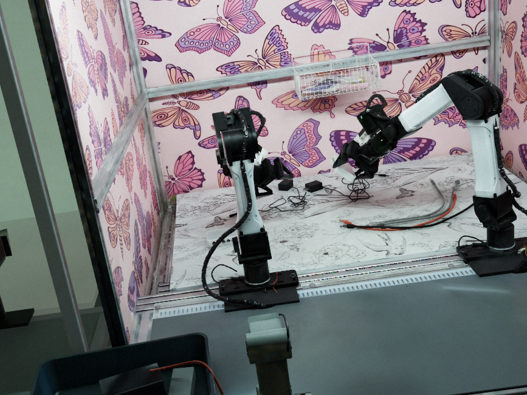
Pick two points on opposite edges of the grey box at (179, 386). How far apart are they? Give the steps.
Real size ≈ 4.8 cm
Edges: (170, 385), (194, 388)
Apparent size = sqrt((194 - 170)^2 + (388 - 385)^2) = 24 px
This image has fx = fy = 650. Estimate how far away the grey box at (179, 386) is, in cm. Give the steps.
Distance from the camera = focal length * real size / apparent size = 650 * 4.8 / 24 = 130.0 cm
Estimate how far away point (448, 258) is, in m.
1.649
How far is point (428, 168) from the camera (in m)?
2.257
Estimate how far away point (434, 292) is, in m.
1.503
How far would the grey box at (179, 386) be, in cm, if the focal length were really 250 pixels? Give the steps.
Distance from the camera = focal length * real size / apparent size = 250 * 4.8 / 24 = 50.0 cm
